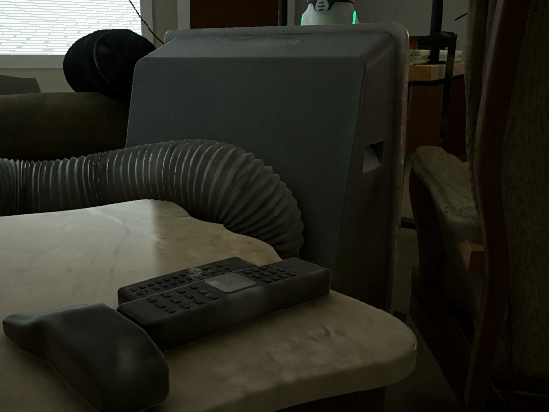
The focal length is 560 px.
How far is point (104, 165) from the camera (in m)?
0.89
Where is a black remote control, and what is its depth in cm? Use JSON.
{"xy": [176, 320], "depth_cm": 39.3}
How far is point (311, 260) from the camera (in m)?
0.88
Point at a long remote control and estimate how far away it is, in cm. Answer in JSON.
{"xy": [109, 377], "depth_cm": 30.3}
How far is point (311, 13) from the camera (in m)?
1.47
